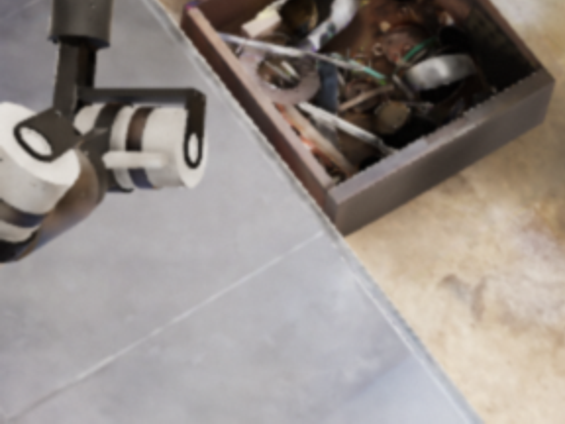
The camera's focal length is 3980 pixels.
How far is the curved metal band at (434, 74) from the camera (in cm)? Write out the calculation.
True size: about 8.5 cm
Opposite edges: (402, 77), (476, 71)
Apparent size = sqrt((476 - 402)^2 + (77 - 71)^2) = 74 px
Depth = focal length * true size / apparent size = 3980 * 8.5 / 74 = 457.2 cm
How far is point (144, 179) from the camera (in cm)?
388.7
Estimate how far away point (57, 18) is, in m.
3.946
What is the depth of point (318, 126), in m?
4.501
